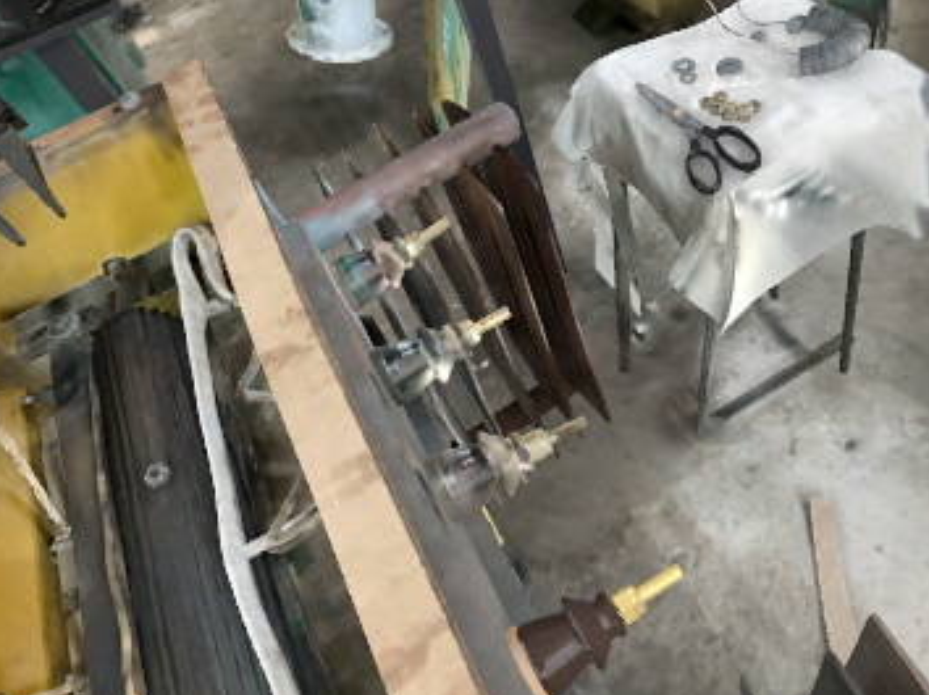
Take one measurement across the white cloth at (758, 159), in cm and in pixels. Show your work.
Physical span ≈ 36.7 cm
Edge pixels: (698, 24), (804, 264)
Span in pixels = √((804 - 698)² + (264 - 24)²) = 262 px
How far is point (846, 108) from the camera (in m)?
0.955
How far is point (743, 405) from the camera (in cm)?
147.9
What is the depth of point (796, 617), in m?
1.298
